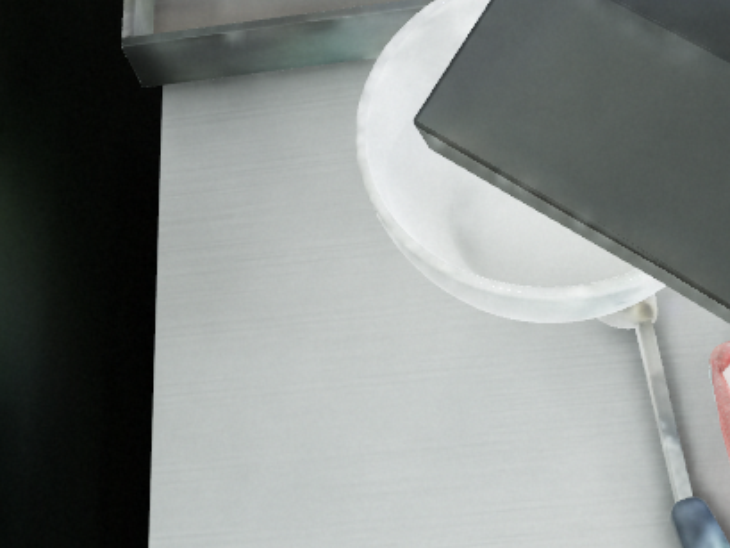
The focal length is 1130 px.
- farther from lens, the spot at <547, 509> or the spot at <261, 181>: The spot at <261, 181>
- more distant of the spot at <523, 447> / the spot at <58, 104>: The spot at <58, 104>
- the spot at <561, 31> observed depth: 191 mm
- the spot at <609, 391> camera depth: 486 mm
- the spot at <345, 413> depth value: 497 mm
